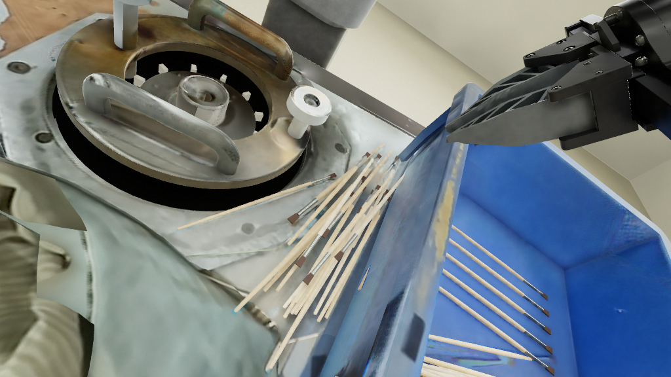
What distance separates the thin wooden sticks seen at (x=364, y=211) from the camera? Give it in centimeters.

34.5 cm.

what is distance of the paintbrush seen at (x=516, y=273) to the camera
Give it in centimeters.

41.5 cm.

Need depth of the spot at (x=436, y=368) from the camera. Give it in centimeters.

27.5 cm.

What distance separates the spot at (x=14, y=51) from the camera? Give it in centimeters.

28.2 cm.

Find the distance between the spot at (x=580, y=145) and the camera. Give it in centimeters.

17.6 cm.

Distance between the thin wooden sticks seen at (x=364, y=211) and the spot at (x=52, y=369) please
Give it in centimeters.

26.0 cm.

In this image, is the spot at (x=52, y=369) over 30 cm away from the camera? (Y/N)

N.

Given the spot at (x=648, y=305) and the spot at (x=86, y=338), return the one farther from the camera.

The spot at (x=648, y=305).

